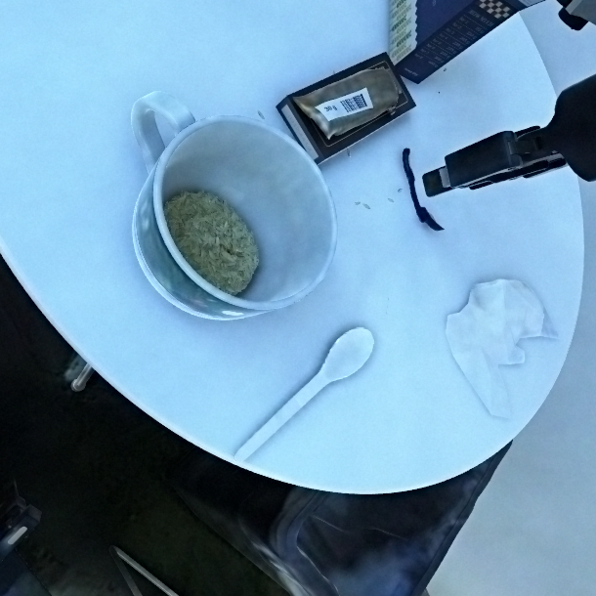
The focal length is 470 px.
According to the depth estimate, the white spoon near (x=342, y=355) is 40.0 cm from the camera.
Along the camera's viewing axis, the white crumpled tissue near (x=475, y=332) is 49.3 cm out.
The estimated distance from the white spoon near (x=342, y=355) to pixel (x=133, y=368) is 17.0 cm.
